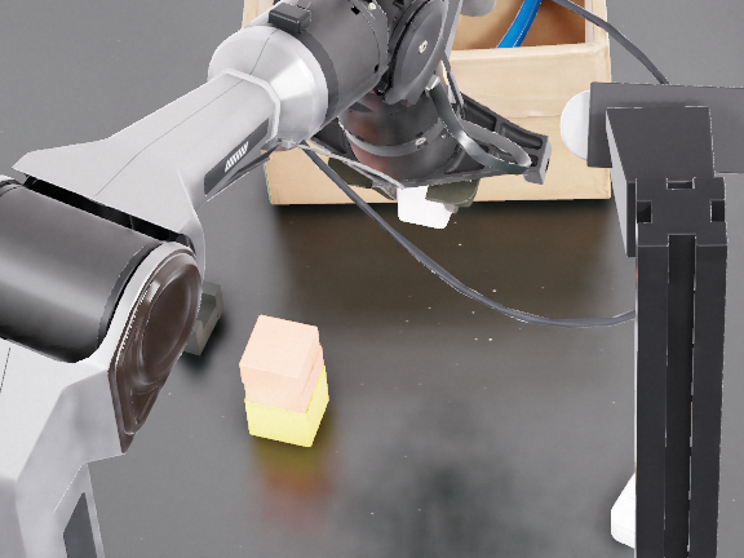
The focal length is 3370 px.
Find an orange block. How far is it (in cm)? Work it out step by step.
Location: (268, 367)
Endpoints: (272, 406), (291, 321)
Size in pixels = sqrt((291 - 272)**2 + (406 - 321)**2) = 87 px
Actual size ~ 4.7 cm
Depth = focal length * actual size / size in pixels = 3370 * 4.7 / 87 = 182.1 cm
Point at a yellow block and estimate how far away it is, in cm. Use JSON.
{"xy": [274, 428], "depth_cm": 182.0}
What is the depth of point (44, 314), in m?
1.34
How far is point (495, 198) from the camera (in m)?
1.91
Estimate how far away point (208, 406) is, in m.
1.85
